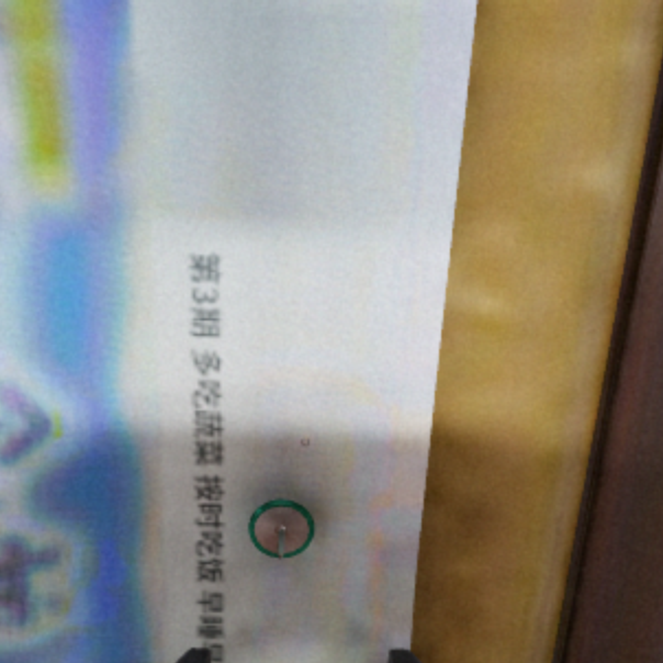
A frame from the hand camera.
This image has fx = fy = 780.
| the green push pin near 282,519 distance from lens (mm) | 130 |
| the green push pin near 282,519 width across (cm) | 1 |
